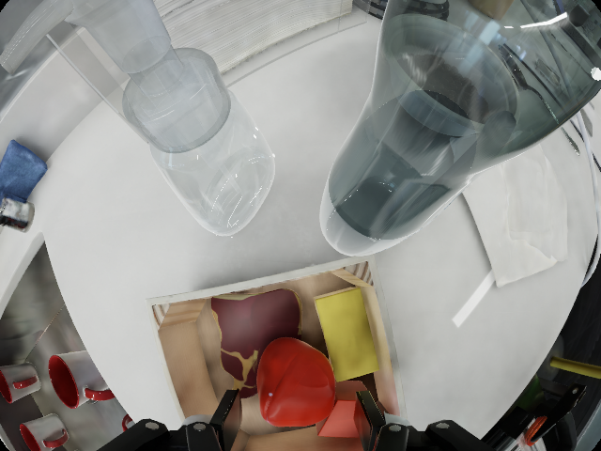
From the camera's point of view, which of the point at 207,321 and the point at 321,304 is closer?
the point at 321,304

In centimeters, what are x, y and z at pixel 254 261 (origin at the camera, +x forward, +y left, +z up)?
(19.0, 3.5, -2.8)

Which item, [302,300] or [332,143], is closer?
[302,300]

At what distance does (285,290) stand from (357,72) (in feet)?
0.736

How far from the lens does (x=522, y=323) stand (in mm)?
173

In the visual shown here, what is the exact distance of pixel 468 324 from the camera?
0.177m

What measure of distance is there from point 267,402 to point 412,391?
129 mm

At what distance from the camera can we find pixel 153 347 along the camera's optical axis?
0.573 ft

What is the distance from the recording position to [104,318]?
0.179m

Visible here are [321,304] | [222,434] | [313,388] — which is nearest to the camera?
[222,434]

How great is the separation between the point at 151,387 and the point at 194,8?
0.325 m

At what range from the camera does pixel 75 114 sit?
0.692 feet

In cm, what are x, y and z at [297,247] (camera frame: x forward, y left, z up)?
(19.2, 0.2, -1.7)

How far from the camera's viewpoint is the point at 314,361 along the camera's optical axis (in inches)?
5.21

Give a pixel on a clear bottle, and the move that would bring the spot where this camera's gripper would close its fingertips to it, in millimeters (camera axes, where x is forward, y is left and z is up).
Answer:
(222, 191), offset (6, 39, 118)

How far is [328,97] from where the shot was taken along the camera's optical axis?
0.221 m

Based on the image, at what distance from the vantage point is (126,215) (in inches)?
7.82

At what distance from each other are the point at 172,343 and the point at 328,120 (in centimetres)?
21.4
